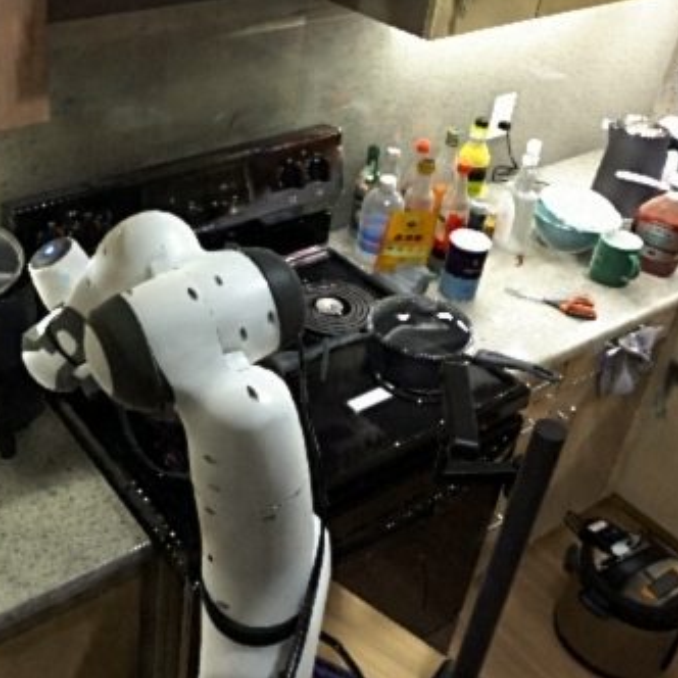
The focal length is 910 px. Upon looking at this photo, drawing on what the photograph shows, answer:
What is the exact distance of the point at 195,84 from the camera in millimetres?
1731

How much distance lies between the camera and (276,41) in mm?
1811

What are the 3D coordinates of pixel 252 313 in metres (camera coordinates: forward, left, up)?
(0.829, 0.081, 0.024)

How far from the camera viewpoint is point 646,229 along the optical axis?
7.357 ft

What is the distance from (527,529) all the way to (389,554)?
0.632m

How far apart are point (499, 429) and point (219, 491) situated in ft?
3.352

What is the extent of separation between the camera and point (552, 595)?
8.534ft

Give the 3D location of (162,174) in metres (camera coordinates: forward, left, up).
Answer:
(1.665, 0.334, 0.311)

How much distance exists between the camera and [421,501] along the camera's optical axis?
1707 mm

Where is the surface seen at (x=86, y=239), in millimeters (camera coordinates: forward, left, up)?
(1583, 457, 179)

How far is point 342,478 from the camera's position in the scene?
150.5 cm

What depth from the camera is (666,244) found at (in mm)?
2231

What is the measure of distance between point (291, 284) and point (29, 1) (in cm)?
59.3

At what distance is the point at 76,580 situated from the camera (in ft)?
4.382

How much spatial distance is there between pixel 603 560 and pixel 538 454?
4.493 feet

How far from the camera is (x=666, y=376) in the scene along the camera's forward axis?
8.301ft
